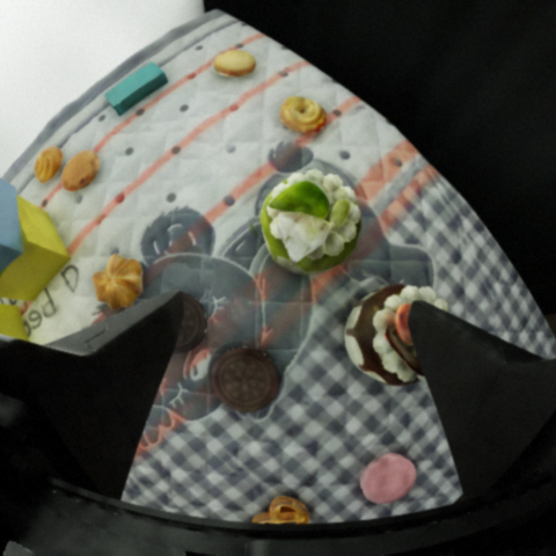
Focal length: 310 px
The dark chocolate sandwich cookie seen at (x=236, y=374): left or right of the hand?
Left.
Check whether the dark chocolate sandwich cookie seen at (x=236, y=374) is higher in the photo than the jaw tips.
No.
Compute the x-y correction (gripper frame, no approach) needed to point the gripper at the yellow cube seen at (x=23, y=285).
Left 8.6 inches, then down 1.0 inches.
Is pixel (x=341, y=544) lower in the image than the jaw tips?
Yes.
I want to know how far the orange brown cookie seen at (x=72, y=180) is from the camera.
Approx. 8.8 inches.
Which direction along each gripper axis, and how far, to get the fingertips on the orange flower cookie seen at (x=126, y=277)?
Left 4.8 inches, then down 1.1 inches, then forward 3.7 inches.
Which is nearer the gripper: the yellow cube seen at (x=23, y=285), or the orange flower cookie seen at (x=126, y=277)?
The orange flower cookie.
